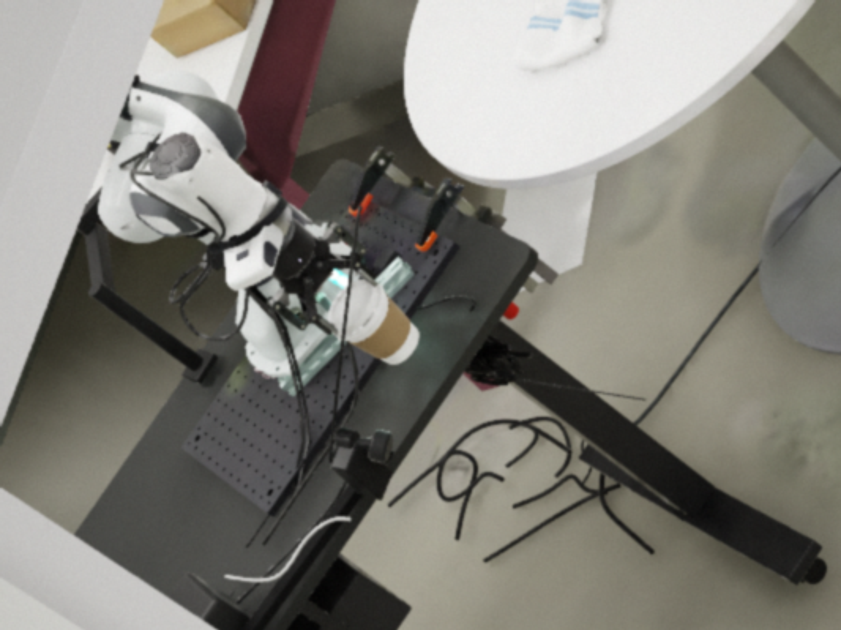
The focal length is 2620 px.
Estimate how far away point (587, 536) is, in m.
4.42
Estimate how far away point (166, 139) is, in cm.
324.0
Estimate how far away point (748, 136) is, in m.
4.74
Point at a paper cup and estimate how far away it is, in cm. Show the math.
Location: (395, 340)
Endpoints: (373, 355), (405, 315)
Size in pixels = √((405 - 373)² + (355 - 315)²) = 51 px
Physical size ≈ 6.6 cm
Distance = focal length · physical size / size in pixels = 2620 · 6.6 / 51 = 339.1 cm
